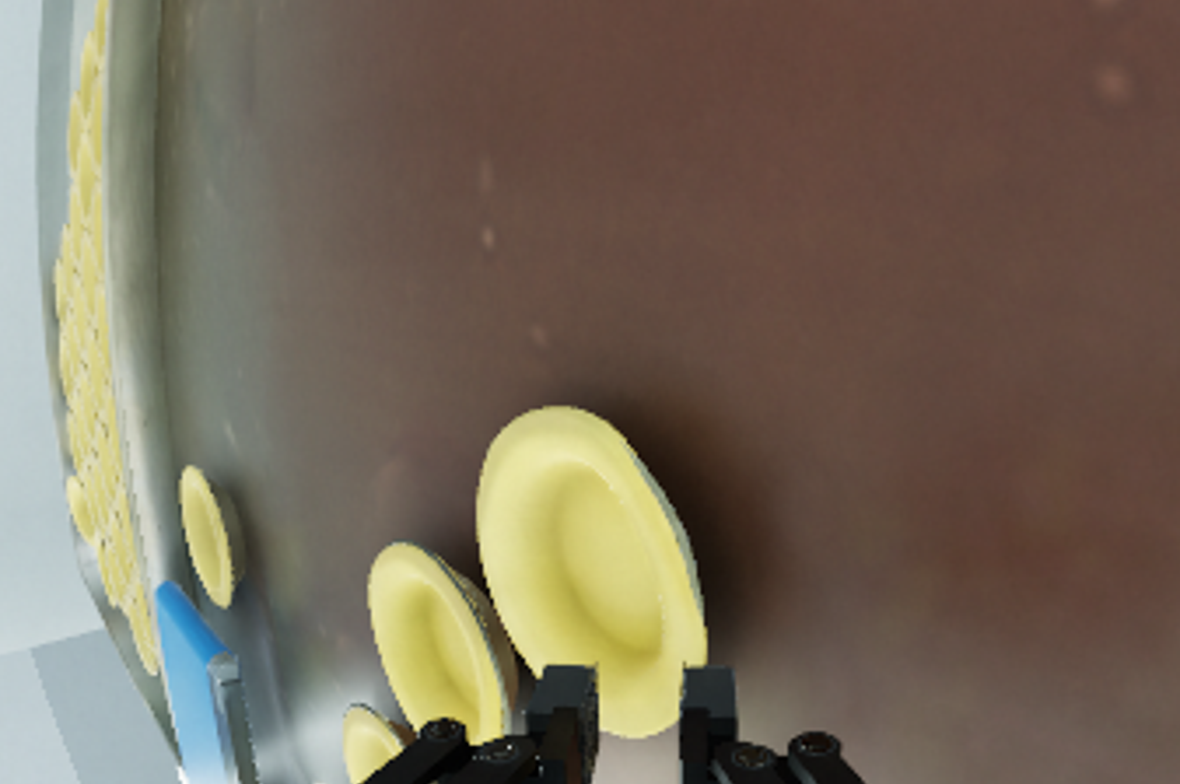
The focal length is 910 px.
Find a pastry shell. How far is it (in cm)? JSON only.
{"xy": [590, 505], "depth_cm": 20.9}
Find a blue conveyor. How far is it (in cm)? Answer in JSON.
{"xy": [194, 631], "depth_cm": 39.4}
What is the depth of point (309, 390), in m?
0.32
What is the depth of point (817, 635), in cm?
17.0
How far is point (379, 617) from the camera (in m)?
0.27
